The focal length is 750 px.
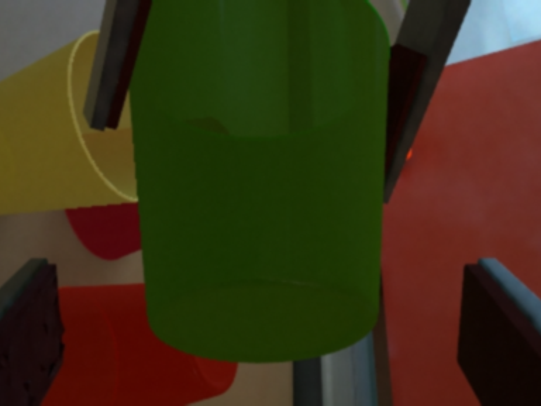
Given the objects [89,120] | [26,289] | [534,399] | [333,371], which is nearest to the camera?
[534,399]

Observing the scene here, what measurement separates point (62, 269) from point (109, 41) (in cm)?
23.6

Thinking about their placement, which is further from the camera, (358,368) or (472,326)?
(358,368)

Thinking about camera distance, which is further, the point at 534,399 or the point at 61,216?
the point at 61,216

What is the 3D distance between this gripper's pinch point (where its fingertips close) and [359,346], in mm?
591

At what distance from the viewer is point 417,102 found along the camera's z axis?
0.21m

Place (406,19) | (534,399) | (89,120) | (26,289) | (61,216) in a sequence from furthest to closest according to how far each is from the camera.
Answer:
(61,216)
(406,19)
(89,120)
(26,289)
(534,399)

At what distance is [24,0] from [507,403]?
0.37 meters

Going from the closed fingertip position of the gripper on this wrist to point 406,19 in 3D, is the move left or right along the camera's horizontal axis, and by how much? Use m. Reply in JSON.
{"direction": "right", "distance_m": 0.043}

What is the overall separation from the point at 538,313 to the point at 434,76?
0.11 metres

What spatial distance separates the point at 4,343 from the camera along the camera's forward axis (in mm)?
115

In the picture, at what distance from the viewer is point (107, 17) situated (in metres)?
0.19

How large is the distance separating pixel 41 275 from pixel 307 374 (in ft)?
1.87

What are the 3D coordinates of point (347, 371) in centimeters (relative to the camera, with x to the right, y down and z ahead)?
(6.9, 15.2, 67.7)

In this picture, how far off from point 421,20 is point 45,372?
145 millimetres

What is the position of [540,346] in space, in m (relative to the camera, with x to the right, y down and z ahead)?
(0.040, 0.021, 0.112)

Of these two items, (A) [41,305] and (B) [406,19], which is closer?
(A) [41,305]

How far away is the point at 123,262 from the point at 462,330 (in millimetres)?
327

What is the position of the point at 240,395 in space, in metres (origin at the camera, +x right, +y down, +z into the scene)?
(-0.023, 0.143, 0.558)

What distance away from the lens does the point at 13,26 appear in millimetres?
400

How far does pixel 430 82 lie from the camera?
0.699 ft

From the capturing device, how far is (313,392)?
674 millimetres

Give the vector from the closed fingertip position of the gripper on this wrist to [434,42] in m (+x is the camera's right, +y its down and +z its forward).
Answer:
(0.047, -0.066, 0.061)

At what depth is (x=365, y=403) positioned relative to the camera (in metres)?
0.70

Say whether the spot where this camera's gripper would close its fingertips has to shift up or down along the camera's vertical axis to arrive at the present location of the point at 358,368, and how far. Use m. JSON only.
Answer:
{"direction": "down", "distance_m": 0.133}

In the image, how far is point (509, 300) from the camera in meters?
0.13

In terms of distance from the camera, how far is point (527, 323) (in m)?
0.12
